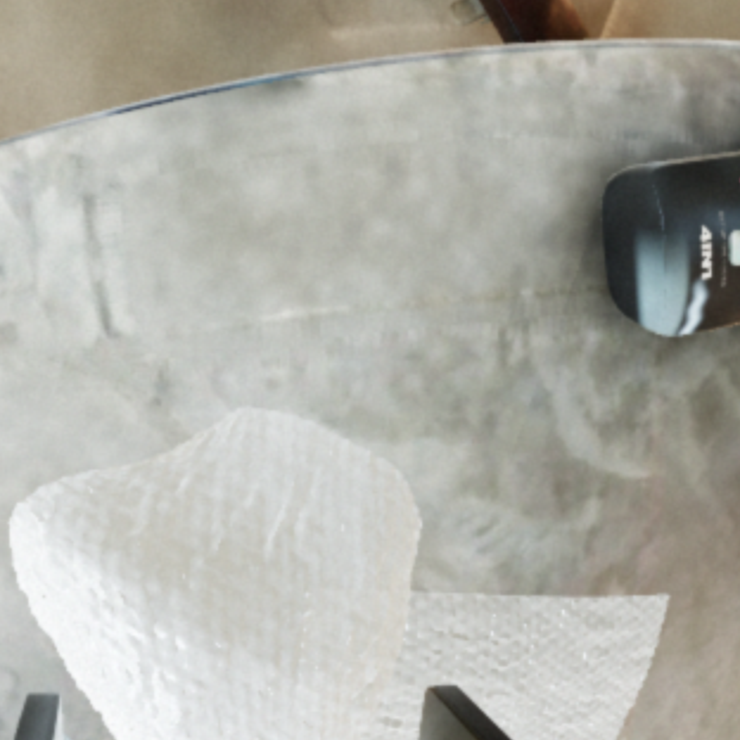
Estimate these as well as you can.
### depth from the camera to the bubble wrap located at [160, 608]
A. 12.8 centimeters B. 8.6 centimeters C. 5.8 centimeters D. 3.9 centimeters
A

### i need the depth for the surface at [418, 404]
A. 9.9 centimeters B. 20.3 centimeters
B

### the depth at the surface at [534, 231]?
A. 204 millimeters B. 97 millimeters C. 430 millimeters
A

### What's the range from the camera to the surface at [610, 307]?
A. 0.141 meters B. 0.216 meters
B

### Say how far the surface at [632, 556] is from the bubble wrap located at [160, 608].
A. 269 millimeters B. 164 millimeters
B

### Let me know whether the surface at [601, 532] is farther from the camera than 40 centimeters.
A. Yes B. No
B

